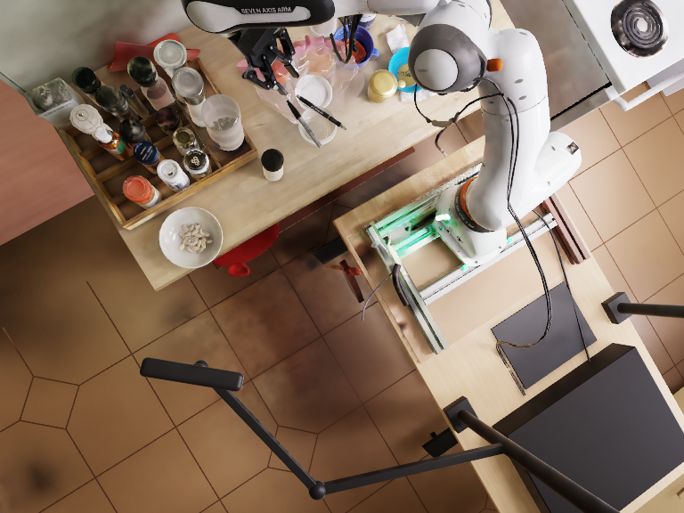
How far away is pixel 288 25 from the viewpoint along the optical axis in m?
0.746

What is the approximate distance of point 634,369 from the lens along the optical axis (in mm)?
1236

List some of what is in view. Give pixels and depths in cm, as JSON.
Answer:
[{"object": "white bowl", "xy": [168, 231], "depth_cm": 111.4}, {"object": "blue container", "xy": [370, 49], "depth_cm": 120.9}, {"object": "cylindrical container", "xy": [188, 82], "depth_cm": 97.1}, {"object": "tall translucent container", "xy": [223, 137], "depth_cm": 102.5}, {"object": "jar", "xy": [143, 151], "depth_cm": 103.3}]

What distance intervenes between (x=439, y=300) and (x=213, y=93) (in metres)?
0.797

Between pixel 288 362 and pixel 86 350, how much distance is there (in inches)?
32.51

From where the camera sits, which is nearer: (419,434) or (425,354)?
(425,354)

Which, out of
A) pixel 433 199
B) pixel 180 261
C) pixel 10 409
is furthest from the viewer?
pixel 10 409

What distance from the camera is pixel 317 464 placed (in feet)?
6.650

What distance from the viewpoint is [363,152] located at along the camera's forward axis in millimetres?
1217

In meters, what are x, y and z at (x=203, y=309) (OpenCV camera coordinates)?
(-0.592, 0.228, 2.006)

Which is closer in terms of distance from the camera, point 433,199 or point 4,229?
point 433,199

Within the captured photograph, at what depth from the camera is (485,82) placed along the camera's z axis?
739 millimetres

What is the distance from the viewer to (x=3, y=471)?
73.45 inches

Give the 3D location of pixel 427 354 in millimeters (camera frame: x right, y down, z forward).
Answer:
(234, 266, 1248)

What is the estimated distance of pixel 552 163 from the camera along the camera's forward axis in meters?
0.871

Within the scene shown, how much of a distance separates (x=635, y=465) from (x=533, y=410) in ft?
1.020

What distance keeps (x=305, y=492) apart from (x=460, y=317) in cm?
123.1

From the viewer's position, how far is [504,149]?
81.1cm
